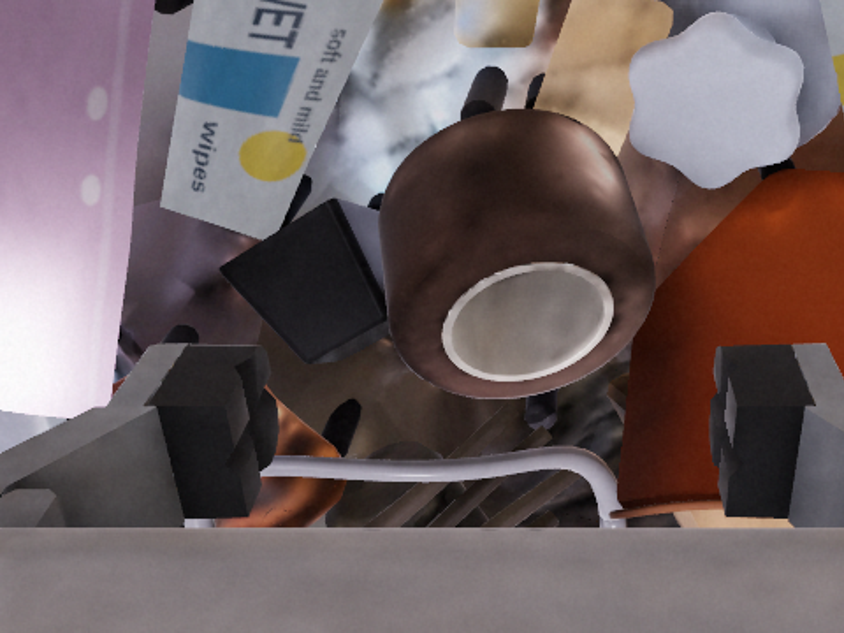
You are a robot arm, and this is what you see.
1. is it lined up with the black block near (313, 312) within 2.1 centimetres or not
nope
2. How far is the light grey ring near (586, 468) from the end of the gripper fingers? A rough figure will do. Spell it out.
six centimetres
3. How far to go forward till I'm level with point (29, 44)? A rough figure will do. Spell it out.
five centimetres
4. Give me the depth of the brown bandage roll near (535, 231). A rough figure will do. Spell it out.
fifteen centimetres
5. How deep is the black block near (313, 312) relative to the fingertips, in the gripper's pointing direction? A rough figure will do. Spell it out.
five centimetres
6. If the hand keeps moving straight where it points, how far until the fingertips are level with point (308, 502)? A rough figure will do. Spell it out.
four centimetres
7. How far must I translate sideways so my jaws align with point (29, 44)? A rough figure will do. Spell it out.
left: eight centimetres
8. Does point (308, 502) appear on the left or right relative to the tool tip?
left
